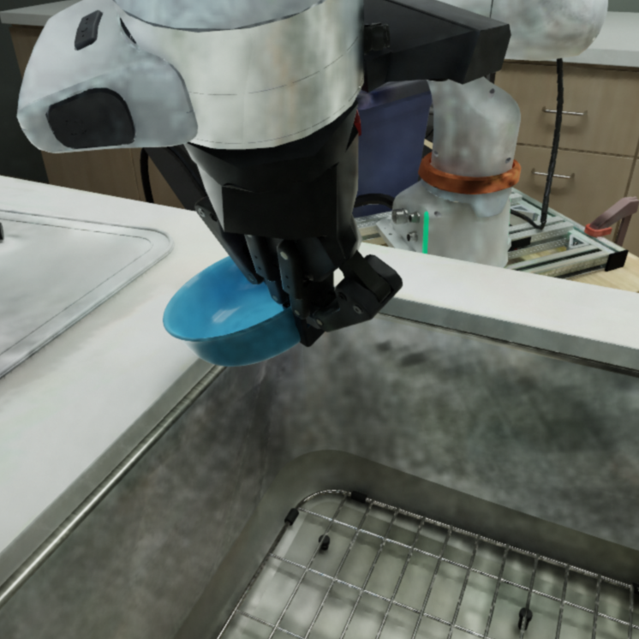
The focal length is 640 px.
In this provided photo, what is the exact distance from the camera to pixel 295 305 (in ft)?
1.182

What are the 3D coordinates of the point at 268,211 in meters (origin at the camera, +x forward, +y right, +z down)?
(0.272, -0.022, -0.046)

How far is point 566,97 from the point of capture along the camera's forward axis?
61.77 inches

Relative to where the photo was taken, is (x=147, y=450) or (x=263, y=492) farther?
(x=263, y=492)

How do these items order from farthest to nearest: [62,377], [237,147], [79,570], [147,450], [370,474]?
[370,474] > [62,377] > [147,450] > [79,570] > [237,147]

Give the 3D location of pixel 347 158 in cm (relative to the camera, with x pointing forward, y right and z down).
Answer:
(27.3, 1.2, -6.9)

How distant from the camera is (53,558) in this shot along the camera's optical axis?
1.210ft

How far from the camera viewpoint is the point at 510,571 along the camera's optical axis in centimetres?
59.4

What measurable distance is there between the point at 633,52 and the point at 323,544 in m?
1.371

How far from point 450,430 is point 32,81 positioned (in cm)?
46.5

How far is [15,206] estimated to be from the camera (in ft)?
2.406

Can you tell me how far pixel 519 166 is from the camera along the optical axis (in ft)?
2.824

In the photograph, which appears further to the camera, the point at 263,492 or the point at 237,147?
the point at 263,492

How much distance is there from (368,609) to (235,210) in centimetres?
43.0

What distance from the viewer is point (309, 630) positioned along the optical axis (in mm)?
530

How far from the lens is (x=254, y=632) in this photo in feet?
1.805

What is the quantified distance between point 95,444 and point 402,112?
77.1 cm
